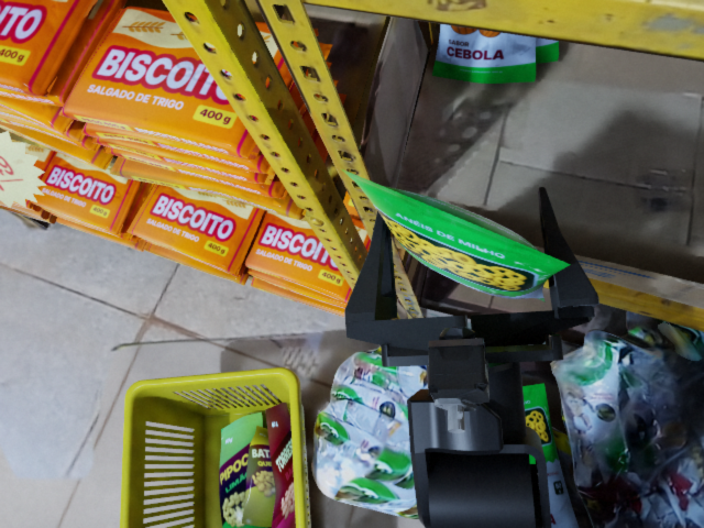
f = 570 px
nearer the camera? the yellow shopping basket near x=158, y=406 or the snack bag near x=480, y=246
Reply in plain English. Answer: Comparing the yellow shopping basket near x=158, y=406 and the snack bag near x=480, y=246, the smaller distance from the camera belongs to the snack bag.
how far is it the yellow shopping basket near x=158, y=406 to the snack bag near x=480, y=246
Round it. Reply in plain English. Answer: The yellow shopping basket near x=158, y=406 and the snack bag near x=480, y=246 are 88 cm apart.
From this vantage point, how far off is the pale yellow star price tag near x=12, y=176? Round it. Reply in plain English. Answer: The camera depth at the pale yellow star price tag near x=12, y=176 is 74 cm.
